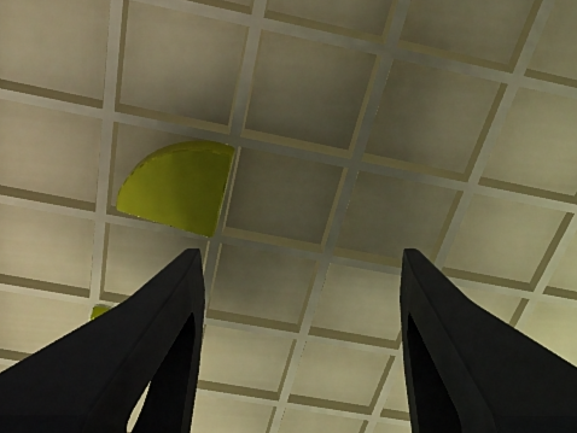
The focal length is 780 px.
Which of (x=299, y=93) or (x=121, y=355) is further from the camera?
(x=299, y=93)

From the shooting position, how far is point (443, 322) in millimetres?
122

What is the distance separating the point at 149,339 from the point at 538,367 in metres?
0.059

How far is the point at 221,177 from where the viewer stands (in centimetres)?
18.5

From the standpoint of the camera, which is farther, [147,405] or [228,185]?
[228,185]

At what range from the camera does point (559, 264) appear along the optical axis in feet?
0.675

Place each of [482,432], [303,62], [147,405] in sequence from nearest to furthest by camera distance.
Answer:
1. [482,432]
2. [147,405]
3. [303,62]

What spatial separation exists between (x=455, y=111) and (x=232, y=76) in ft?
0.171

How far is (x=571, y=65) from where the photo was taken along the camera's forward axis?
173 millimetres

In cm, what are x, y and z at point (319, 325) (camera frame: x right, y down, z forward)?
(0.9, 3.1, 22.2)

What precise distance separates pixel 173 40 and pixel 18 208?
6.3 centimetres

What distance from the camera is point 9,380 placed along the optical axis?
0.104 meters

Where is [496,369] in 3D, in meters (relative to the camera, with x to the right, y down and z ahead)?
(0.028, 0.021, 0.105)

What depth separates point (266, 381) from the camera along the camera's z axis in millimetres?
236

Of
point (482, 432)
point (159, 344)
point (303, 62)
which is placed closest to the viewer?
point (482, 432)

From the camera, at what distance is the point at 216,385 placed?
23.6cm

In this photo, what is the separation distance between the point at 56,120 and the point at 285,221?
0.061m

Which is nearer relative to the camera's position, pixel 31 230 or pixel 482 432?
pixel 482 432

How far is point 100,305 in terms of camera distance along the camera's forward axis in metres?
0.216

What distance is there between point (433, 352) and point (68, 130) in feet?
0.346

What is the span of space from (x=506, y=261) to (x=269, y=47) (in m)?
0.086

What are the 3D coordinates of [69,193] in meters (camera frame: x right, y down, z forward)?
(-0.055, -0.006, 0.198)

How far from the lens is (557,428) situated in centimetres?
9.1
